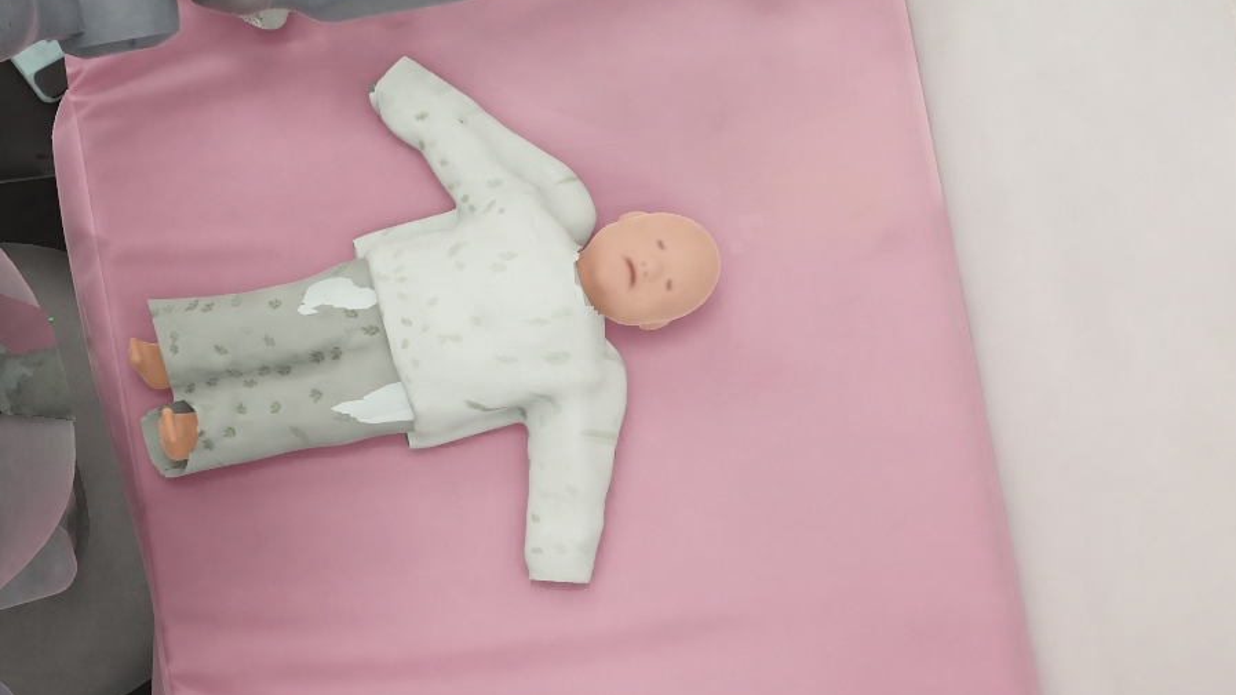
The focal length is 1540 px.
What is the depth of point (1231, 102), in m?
1.098
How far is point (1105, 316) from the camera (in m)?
1.297
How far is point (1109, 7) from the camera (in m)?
1.221
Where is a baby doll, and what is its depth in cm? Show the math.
Location: (623, 261)
Endpoints: (621, 216), (673, 319)
Size in pixels = sqrt((673 - 621)^2 + (319 - 216)^2) = 115 px
Physical size ≈ 10.5 cm
Distance = focal length * physical size / size in pixels = 1540 * 10.5 / 115 = 140.6 cm
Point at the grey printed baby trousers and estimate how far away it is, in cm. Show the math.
Location: (269, 363)
Endpoints: (171, 387), (389, 343)
Size in pixels = sqrt((389 - 171)^2 + (387 - 343)^2) = 222 px
Physical size ≈ 18.3 cm
Distance = focal length * physical size / size in pixels = 1540 * 18.3 / 222 = 126.9 cm
